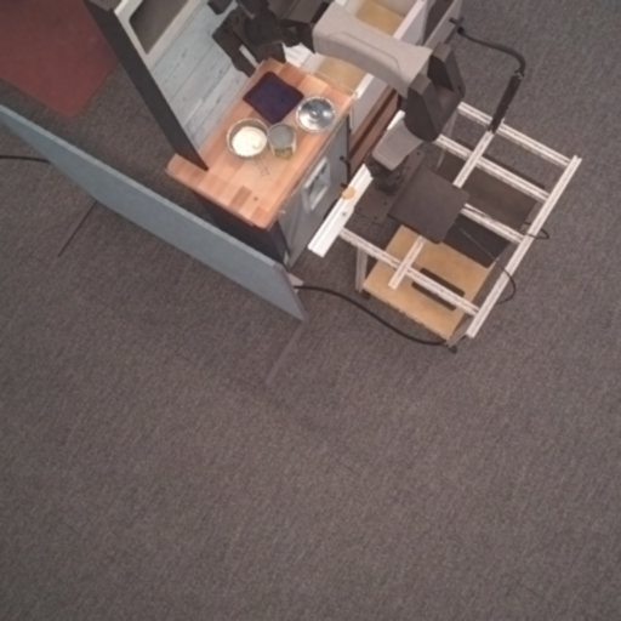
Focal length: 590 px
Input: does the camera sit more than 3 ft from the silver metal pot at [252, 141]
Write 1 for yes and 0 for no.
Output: 1
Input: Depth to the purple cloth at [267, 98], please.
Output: 4.6 ft
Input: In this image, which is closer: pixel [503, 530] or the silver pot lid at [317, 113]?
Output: the silver pot lid at [317, 113]
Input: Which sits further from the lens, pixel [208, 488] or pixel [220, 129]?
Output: pixel [208, 488]
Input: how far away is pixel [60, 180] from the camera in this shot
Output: 6.5 ft
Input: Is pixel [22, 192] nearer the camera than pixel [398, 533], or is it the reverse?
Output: pixel [398, 533]
